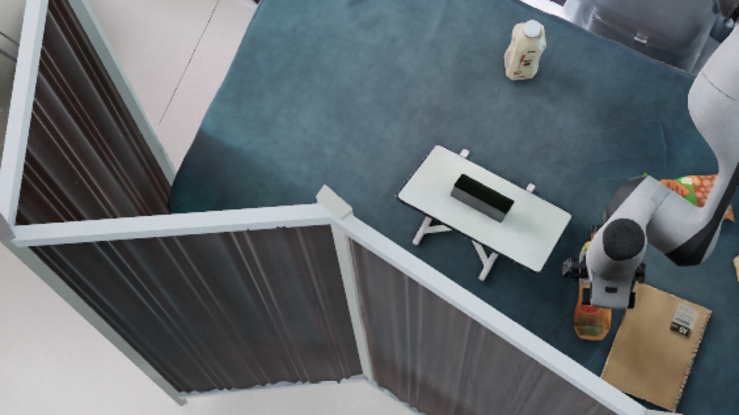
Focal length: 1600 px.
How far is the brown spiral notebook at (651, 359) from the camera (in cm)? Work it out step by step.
Real size ≈ 20.6 cm
Edge pixels: (638, 397), (676, 296)
Apparent size = √((676 − 638)² + (397 − 296)²) = 108 px
Distance = focal length × real size / apparent size = 1600 × 20.6 / 108 = 305.2 cm
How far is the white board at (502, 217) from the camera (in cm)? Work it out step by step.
Real size ≈ 30.1 cm
Edge pixels: (414, 170), (557, 246)
Apparent size = √((557 − 414)² + (246 − 170)²) = 162 px
Distance = focal length × real size / apparent size = 1600 × 30.1 / 162 = 297.3 cm
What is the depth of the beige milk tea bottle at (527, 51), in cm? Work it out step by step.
Real size ≈ 6.2 cm
Edge pixels: (509, 45), (541, 56)
Apparent size = √((541 − 509)² + (56 − 45)²) = 34 px
Distance = focal length × real size / apparent size = 1600 × 6.2 / 34 = 291.8 cm
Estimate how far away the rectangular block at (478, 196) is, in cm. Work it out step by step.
Real size ≈ 11.2 cm
Edge pixels: (454, 183), (508, 212)
Apparent size = √((508 − 454)² + (212 − 183)²) = 61 px
Distance = focal length × real size / apparent size = 1600 × 11.2 / 61 = 293.8 cm
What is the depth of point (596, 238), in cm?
266.2
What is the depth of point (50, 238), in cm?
215.3
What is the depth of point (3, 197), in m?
2.165
